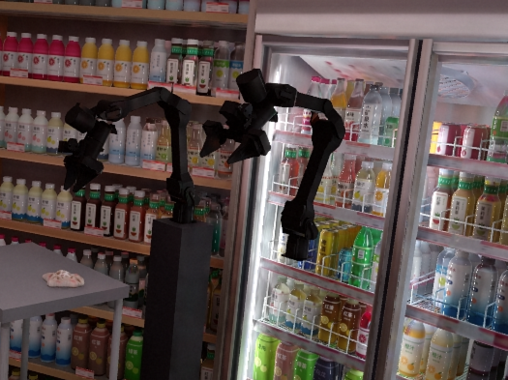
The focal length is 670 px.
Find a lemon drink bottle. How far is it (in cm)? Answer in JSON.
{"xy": [51, 203], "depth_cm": 284.6}
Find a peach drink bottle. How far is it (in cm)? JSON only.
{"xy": [43, 126], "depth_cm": 282.5}
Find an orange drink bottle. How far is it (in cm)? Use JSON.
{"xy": [140, 84], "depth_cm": 265.0}
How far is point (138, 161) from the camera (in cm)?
271.7
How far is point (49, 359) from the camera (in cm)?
298.5
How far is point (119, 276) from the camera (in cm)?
281.3
